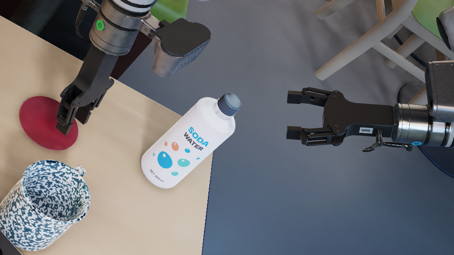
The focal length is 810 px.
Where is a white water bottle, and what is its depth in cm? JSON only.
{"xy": [159, 160], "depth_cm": 119.0}
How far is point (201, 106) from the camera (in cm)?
113.8
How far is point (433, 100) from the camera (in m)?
1.037
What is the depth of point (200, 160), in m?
1.179
